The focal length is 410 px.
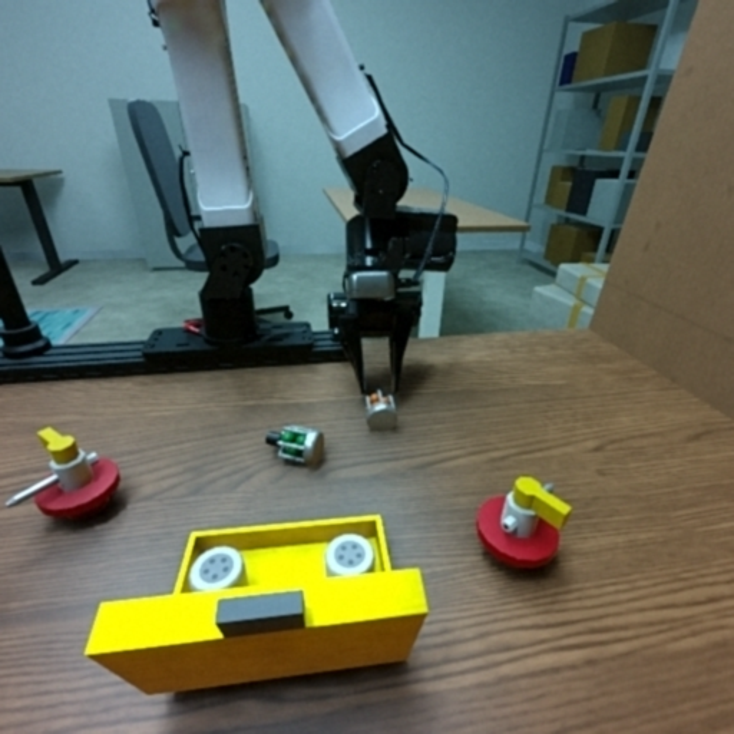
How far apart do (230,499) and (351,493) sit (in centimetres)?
9.6

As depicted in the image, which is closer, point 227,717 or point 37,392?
point 227,717

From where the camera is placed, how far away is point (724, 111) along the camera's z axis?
0.43 meters

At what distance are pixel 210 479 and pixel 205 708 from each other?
165mm

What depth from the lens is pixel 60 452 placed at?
0.28 meters

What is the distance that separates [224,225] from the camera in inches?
16.74

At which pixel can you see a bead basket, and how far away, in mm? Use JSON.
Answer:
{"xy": [377, 417], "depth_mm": 390}

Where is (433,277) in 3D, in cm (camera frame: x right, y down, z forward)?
(25.5, -34.2, 157.1)

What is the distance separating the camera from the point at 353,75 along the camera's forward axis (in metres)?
0.39

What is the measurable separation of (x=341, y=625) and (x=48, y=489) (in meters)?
0.26

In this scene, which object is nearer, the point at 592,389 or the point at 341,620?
the point at 341,620

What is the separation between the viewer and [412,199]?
2.07 metres

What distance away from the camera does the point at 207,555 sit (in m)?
0.24

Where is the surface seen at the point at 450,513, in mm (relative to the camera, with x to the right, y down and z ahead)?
(64, 113, 315)

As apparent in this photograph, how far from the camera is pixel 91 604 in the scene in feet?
0.82

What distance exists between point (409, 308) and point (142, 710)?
0.36 metres

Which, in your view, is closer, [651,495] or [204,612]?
[204,612]

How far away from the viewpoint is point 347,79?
38.5 cm
